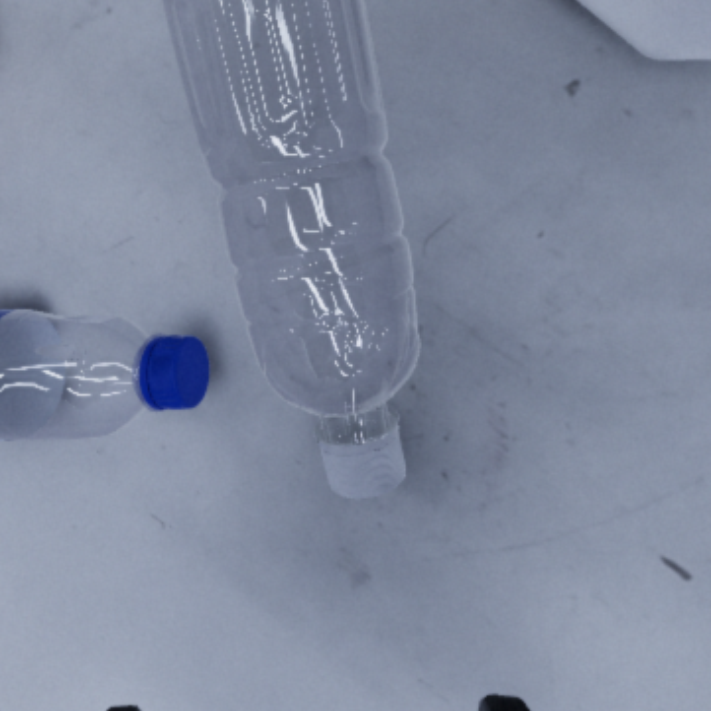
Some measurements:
[request] Which is nearer to the camera, would you say: the clear plastic bottle at [268, 50] or point [615, 538]?
[reply] The clear plastic bottle at [268, 50]
[request] Which is nearer to the camera, would you say: point [532, 572] or point [520, 4]?
[reply] Point [520, 4]
[request] Which is nearer to the camera, would you say: point [479, 652] or point [666, 388]?
[reply] Point [666, 388]
[request] What's the distance from my viewpoint to point [581, 422]?
[reply] 24.8 centimeters
[request] How far from the clear plastic bottle at [268, 50] is point [532, 572]?
[reply] 23.0 centimeters
[request] I want to know how far point [52, 152] is from point [520, 4].
[reply] 21.3 centimeters
[request] What is the depth value of point [52, 152]?
[reply] 26.4 centimeters
